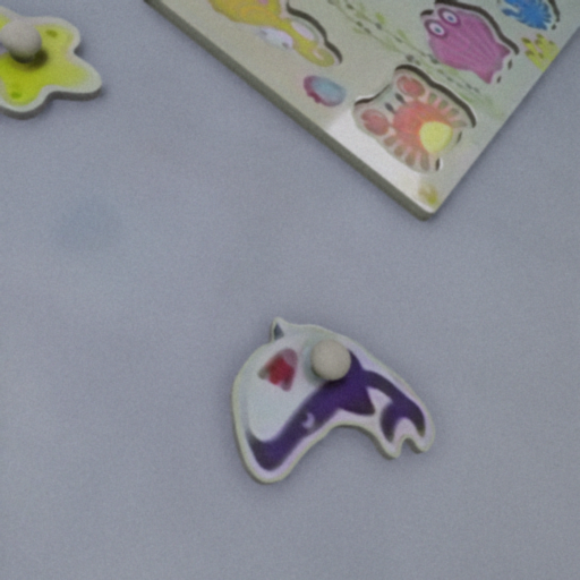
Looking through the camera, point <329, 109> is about 231 millimetres away.
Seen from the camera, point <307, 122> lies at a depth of 227 millimetres.
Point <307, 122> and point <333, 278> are 68 millimetres apart.
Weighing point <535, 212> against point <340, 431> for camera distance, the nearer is point <340, 431>.
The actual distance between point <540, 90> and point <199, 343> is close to 240 millimetres.
